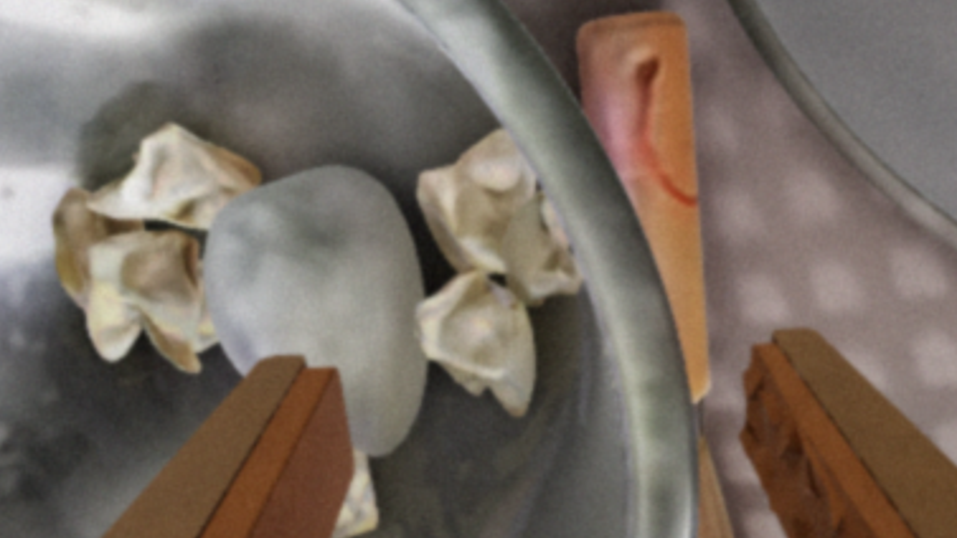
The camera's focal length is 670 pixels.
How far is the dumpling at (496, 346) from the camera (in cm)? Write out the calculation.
Physical size ≈ 3.8 cm
Edge pixels: (434, 296), (535, 378)
Apparent size = √((535 − 434)² + (378 − 296)²) = 130 px
Depth = focal length × physical size / apparent size = 670 × 3.8 / 130 = 19.6 cm
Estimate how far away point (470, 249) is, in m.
0.18
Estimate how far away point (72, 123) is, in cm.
21.2
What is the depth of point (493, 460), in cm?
22.8
